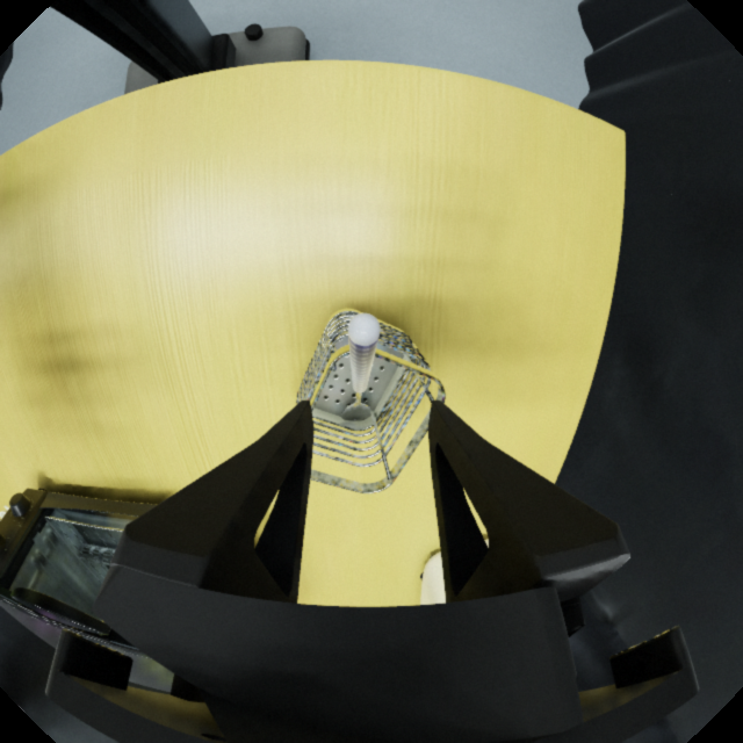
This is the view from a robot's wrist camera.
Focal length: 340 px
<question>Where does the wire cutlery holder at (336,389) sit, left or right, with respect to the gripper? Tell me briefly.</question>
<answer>My answer: left.</answer>
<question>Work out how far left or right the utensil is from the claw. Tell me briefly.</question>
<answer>About 0.003 meters to the left.</answer>
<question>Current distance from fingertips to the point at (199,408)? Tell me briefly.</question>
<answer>About 0.247 meters.</answer>
